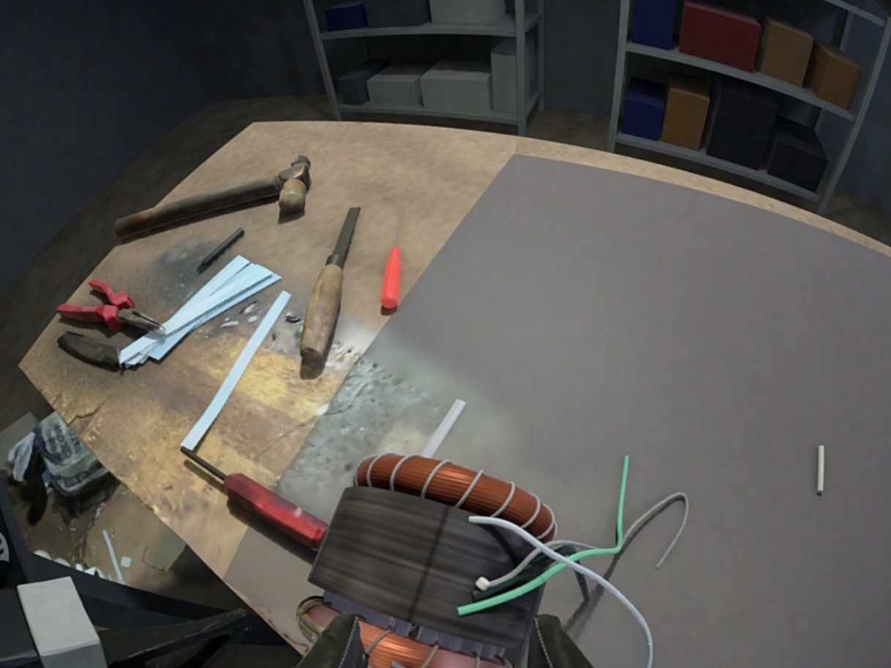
Input: distance from fingertips to the red tool handle near x=253, y=499, in cm?
Output: 22.3
Input: My fingers vs the pale grey wire near x=554, y=556: how far apart, left to right, in cm? Use signs: + is right.
Output: +4.2
Input: How far do the fingertips need to slide left or right to match up with the surface at x=350, y=418, in cm? Use signs: + is right.
Output: -6.8
Input: left or right of the jaws: the surface at x=843, y=569
Output: right
